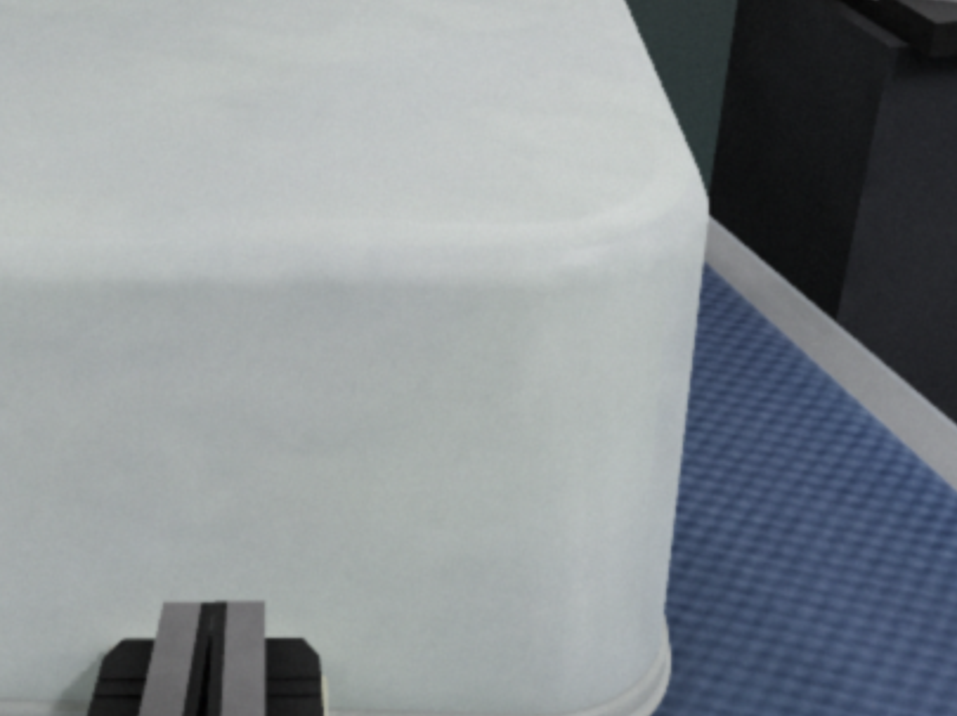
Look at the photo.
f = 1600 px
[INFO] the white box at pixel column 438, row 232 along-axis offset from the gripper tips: 9 cm.
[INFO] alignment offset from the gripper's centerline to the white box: 4 cm to the right / 4 cm up.
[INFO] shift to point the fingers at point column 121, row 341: 2 cm to the left / 2 cm up.
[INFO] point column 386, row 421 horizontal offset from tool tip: 3 cm to the right.
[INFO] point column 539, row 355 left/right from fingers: 5 cm to the right.
